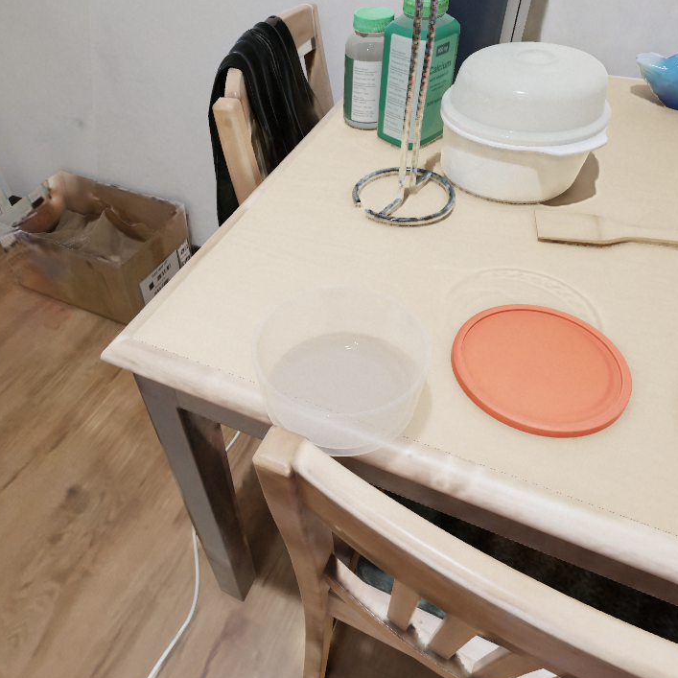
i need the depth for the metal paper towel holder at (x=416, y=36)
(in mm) 582
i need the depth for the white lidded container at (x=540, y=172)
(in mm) 694
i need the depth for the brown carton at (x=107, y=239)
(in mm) 1598
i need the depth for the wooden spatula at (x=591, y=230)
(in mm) 684
